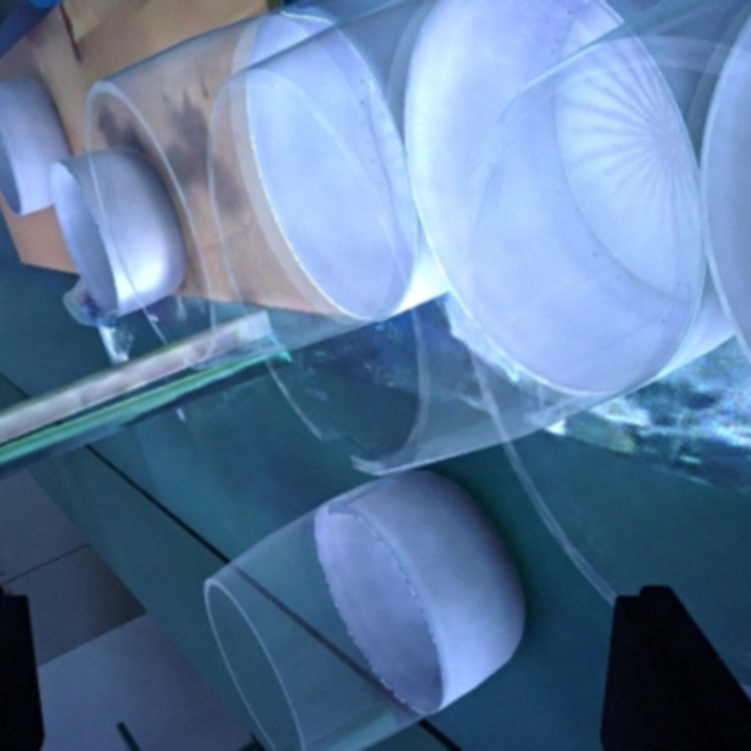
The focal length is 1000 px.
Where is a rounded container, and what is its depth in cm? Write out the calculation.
Position in the image: (425, 628)
Edge pixels: (316, 509), (424, 717)
Size in pixels = √((424 − 316)² + (717 − 509)²) = 234 px
Real size ≈ 15.2 cm
Distance = focal length × real size / size in pixels = 1000 × 15.2 / 234 = 65.0 cm
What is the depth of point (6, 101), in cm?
118.0
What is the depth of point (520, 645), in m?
0.71
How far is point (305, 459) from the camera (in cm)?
95.5
